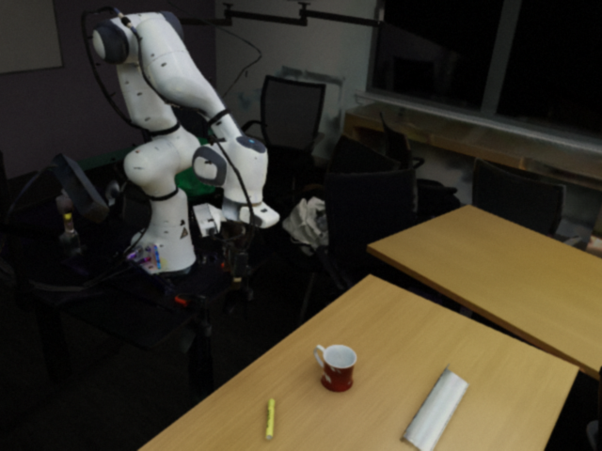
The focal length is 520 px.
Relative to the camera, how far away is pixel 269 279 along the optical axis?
322.5 centimetres

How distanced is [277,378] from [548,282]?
1168mm

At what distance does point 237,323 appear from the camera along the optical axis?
2.832m

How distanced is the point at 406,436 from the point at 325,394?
9.67 inches

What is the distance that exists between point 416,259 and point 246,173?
45.02 inches

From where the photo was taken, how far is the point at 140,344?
134.9cm

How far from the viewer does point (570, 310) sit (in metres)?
1.825

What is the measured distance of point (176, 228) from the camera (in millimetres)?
1536

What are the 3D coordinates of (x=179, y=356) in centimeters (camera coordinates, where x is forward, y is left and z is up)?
(258.6, 59.5, -64.2)

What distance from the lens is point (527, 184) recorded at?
2.368m

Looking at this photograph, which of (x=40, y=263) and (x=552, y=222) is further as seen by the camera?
(x=552, y=222)

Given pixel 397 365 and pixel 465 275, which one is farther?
pixel 465 275

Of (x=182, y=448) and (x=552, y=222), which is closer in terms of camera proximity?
(x=182, y=448)

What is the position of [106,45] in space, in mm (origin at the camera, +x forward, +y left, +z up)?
(1233, 450, 418)

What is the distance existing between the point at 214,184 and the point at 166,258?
1.551 ft

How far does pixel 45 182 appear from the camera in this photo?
1.938 m

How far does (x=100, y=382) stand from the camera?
7.912ft
